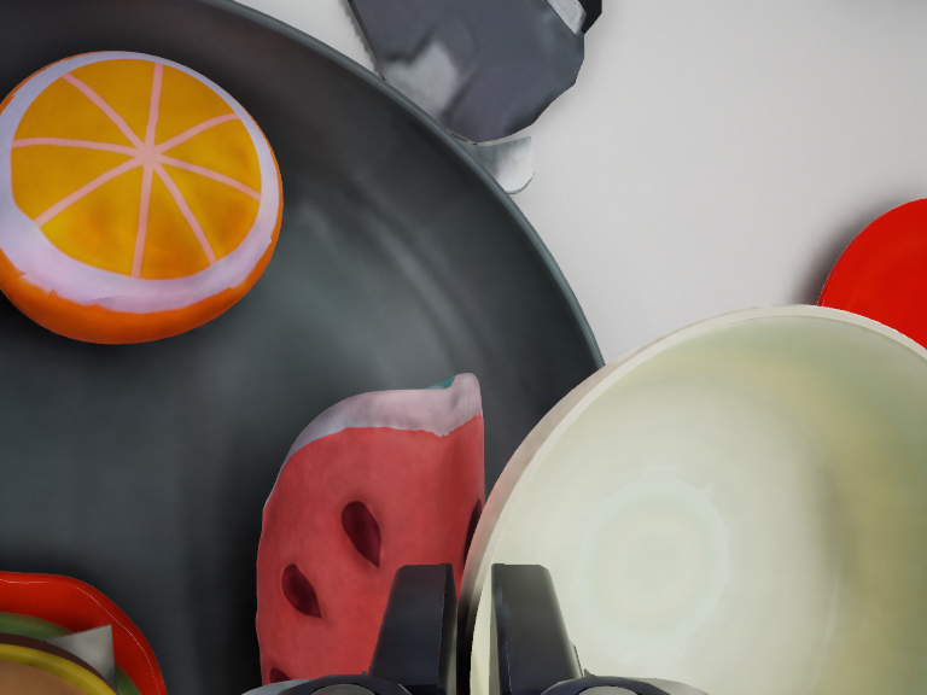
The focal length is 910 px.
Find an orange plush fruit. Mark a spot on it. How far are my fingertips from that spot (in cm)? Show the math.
Where the fingertips would meet: at (471, 649), depth ≈ 10.9 cm
Orange plush fruit: at (112, 157), depth ≈ 15.8 cm
Forward = object depth − fingertip depth = 15.8 − 10.9 = 4.9 cm
Right of the fingertips ≈ -6.2 cm
Down from the fingertips ≈ -6.9 cm
Total distance = √(forward² + right² + down²) = √(4.9² + (-6.2)² + (-6.9)²) = 10.5 cm
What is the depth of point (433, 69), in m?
0.223
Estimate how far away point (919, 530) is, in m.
0.135
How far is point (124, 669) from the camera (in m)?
0.188
